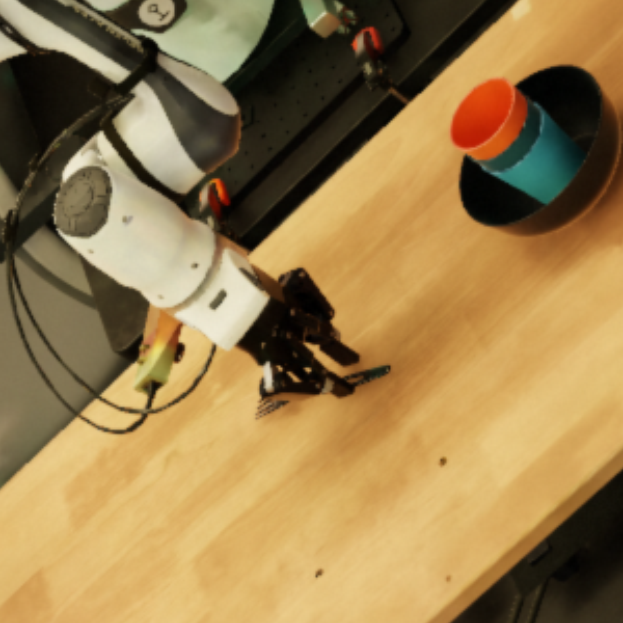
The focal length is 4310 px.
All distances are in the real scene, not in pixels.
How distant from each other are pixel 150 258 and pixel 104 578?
449 millimetres

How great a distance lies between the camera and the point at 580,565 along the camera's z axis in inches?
192.08

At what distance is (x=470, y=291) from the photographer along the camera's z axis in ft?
13.170

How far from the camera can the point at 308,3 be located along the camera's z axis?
14.238ft

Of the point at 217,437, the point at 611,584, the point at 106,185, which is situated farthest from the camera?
the point at 611,584

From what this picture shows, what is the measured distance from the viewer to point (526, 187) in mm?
3943

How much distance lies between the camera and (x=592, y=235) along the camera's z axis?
3.927m

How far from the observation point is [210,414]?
13.803 ft

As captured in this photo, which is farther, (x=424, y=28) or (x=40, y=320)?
(x=40, y=320)

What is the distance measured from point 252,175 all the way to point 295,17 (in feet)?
0.559

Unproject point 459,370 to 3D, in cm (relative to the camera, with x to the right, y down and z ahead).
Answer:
(13.7, 5.4, 396.7)

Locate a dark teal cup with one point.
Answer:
(534,123)

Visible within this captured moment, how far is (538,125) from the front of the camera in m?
3.911

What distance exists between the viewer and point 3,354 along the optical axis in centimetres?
493.0

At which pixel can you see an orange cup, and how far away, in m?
[491, 113], 3.956 m

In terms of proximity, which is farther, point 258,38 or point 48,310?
point 48,310

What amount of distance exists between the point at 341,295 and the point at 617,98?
13.73 inches

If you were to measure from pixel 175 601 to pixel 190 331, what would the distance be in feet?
1.072

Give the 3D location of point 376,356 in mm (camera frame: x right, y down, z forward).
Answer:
(62, 42, 4067)
